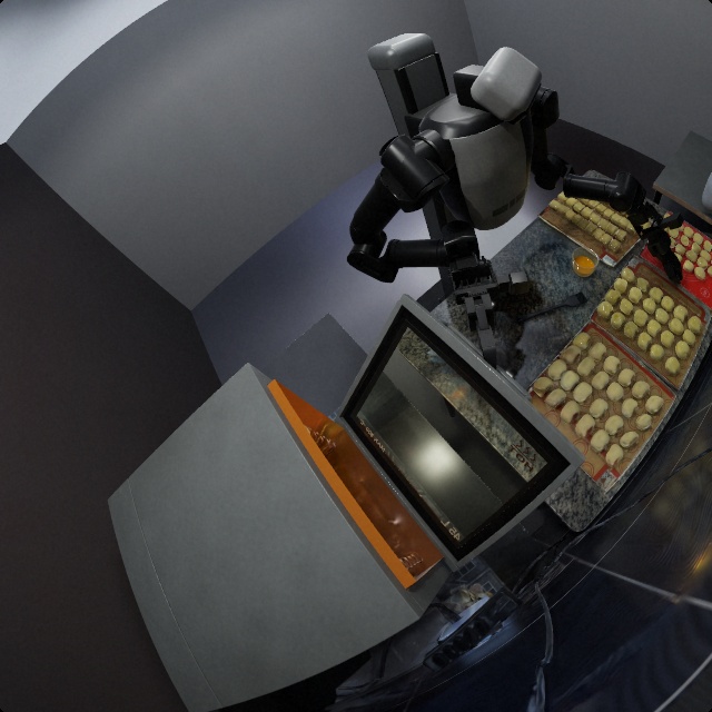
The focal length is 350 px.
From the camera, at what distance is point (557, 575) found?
0.575 m

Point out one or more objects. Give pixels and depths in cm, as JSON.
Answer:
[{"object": "baking tray", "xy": [671, 289], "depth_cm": 77.6}, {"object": "oven door", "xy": [406, 425], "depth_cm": 74.8}, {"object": "grey oven", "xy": [236, 543], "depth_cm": 45.1}]

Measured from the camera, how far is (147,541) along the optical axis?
50.5 centimetres

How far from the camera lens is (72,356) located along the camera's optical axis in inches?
39.53

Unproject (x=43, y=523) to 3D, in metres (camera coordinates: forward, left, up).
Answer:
(0.499, 0.726, -0.389)

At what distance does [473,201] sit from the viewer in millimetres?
723

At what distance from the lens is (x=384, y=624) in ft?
1.101

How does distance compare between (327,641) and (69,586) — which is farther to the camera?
(69,586)

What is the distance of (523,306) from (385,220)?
510mm

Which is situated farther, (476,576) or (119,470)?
(119,470)

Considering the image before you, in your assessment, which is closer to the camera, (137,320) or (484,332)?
(484,332)

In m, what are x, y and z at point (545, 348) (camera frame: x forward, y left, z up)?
(0.881, -0.540, 0.021)

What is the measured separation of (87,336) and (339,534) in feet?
4.605

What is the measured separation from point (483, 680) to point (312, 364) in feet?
3.331

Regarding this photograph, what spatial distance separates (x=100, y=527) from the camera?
65.7 cm

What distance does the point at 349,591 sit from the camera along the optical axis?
0.370 meters

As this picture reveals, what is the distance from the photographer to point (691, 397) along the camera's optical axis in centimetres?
64.7

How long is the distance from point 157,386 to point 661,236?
83.25 inches
